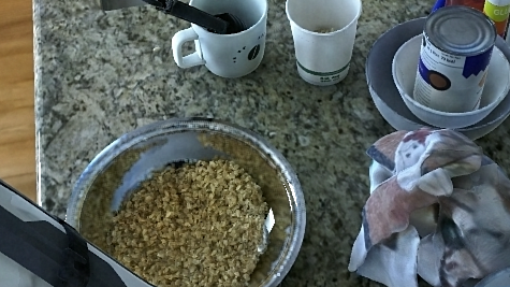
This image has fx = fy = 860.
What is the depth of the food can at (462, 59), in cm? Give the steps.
Actual size ≈ 7.2 cm
Edge pixels: (419, 53), (489, 64)
Size in the image = √((489 − 419)² + (64 − 53)²) = 71 px
Depth = focal length × actual size ÷ size in the image = 860 × 7.2 ÷ 71 = 87.2 cm
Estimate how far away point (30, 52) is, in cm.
235.4
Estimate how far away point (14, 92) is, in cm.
225.9
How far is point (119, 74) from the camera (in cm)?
109.7
